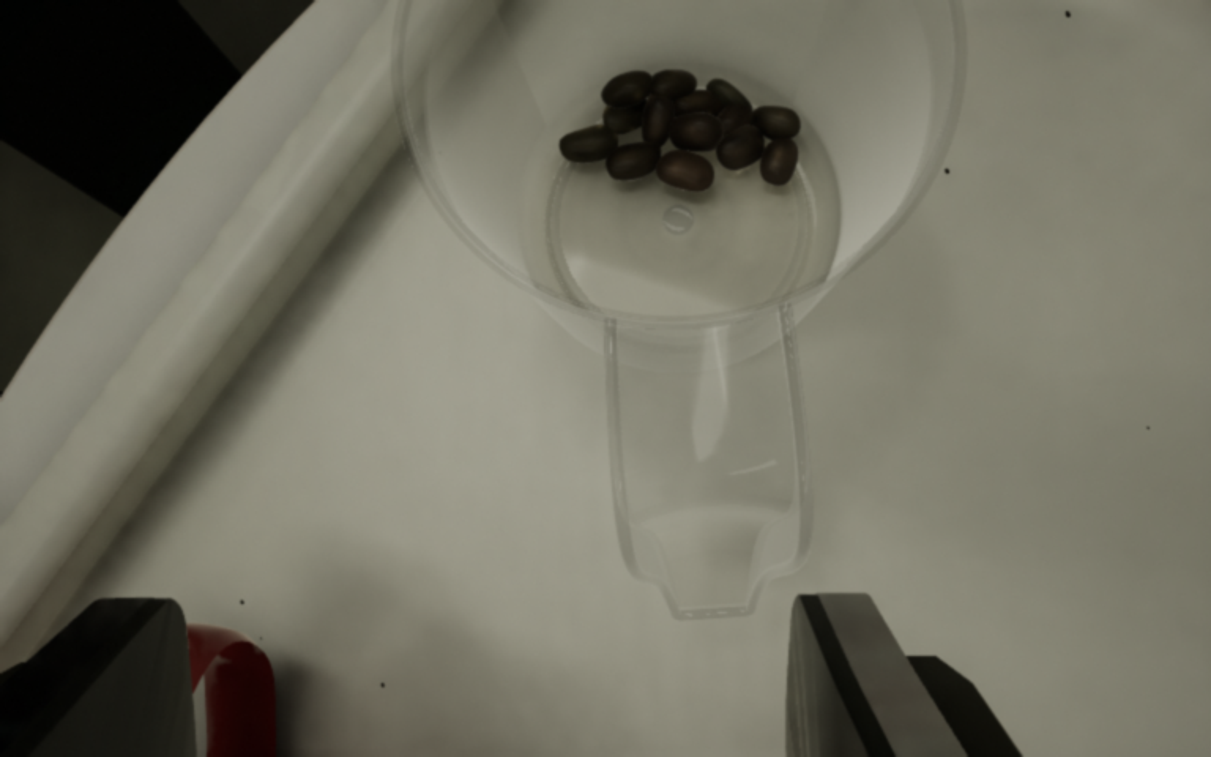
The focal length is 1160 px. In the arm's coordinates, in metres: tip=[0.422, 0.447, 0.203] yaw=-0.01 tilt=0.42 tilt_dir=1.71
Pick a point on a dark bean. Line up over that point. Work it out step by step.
Dark bean: pixel (697, 131)
Spot straight below the gripper: (591, 615)
Error right in the image ≈ 0.023 m
Error up in the image ≈ 0.099 m
Image right, in the arm's axes = (cos(yaw), sin(yaw)) = (cos(-0.01), sin(-0.01)) = (1.000, -0.010)
Image up, in the arm's axes = (-sin(yaw), cos(yaw)) = (0.010, 1.000)
Move = error right · image right + error up · image up = 0.023 · (1.000, -0.010) + 0.099 · (0.010, 1.000) = (0.024, 0.099) m
Target = tip + move = (0.422, 0.447) + (0.024, 0.099) = (0.446, 0.546) m
Distance to move = √(0.024² + 0.099²) = 0.102 m
Lined up already (within 0.02 m)? 0.102 ≥ 0.02, so no
